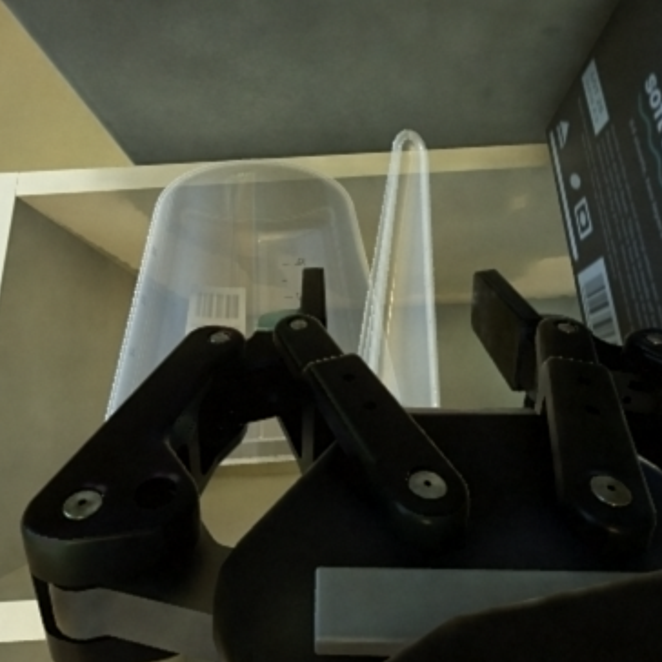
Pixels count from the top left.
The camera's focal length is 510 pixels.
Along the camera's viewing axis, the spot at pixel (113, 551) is 77mm out.
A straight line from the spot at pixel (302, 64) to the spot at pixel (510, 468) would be 150mm long.
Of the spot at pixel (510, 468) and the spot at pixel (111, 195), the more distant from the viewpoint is the spot at pixel (111, 195).
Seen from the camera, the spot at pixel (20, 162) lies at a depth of 662mm.
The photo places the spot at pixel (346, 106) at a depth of 199mm.
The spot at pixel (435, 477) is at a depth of 79mm.
